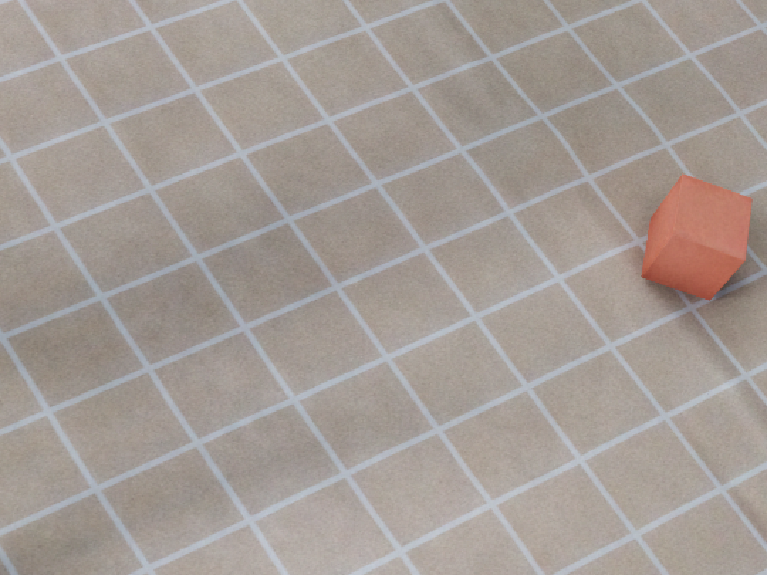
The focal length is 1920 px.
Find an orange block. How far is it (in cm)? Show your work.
Location: (699, 222)
Endpoints: (680, 290), (715, 186)
Apparent size = √((715 − 680)² + (290 − 186)²) = 110 px
Physical size ≈ 4.8 cm
Depth = focal length × physical size / apparent size = 1920 × 4.8 / 110 = 83.8 cm
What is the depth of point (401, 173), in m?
0.856
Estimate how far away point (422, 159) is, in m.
0.862
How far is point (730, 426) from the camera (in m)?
0.820
